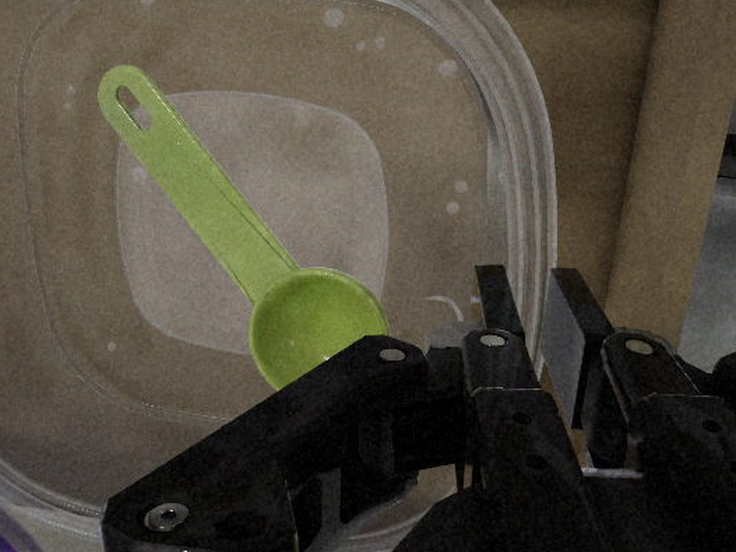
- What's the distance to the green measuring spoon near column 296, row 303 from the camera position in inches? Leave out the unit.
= 8.5
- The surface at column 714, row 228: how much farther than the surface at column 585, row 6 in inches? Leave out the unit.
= 15.8
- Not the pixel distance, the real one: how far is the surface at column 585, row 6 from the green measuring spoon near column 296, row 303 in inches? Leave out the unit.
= 9.3
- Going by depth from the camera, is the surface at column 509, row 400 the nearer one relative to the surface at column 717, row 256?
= Yes.
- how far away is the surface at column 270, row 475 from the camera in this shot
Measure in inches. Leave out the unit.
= 3.6
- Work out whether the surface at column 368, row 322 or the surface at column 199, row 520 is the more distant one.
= surface at column 368, row 322
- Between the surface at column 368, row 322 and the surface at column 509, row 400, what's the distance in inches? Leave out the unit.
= 4.5
